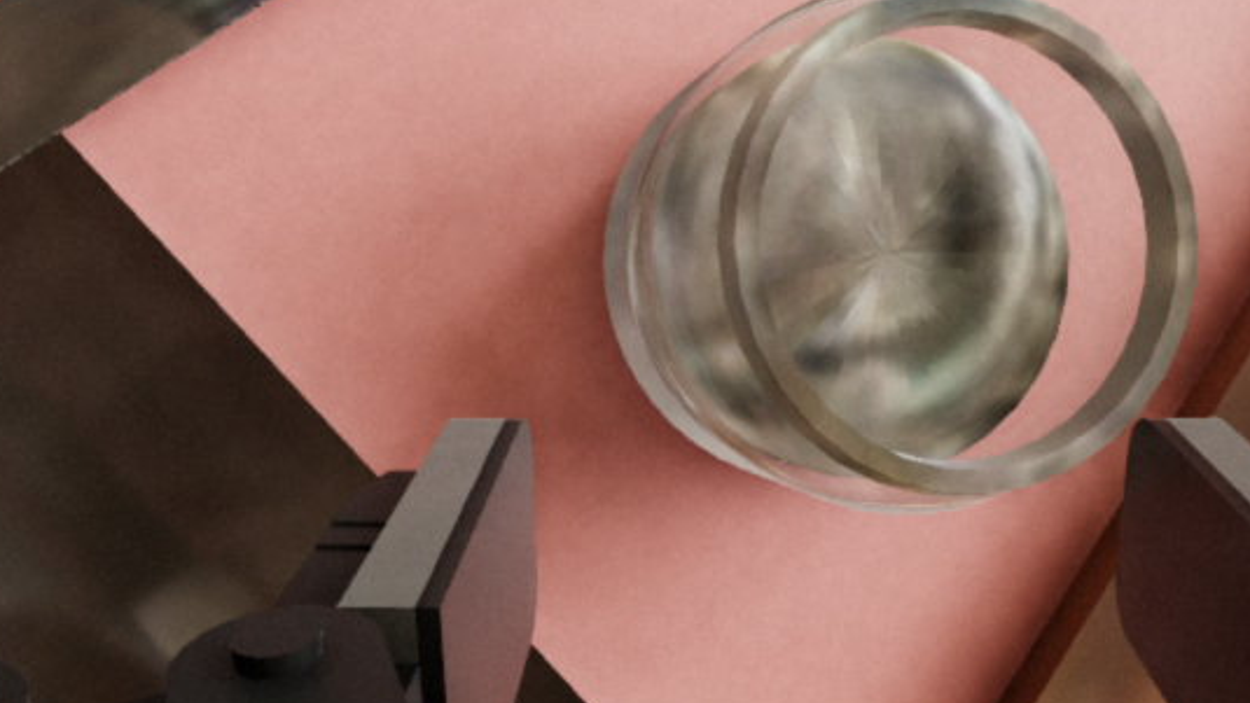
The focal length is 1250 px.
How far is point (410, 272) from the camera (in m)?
0.20
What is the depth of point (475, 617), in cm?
9.1
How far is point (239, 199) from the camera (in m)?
0.20
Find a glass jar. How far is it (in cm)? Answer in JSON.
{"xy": [760, 402], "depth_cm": 16.4}
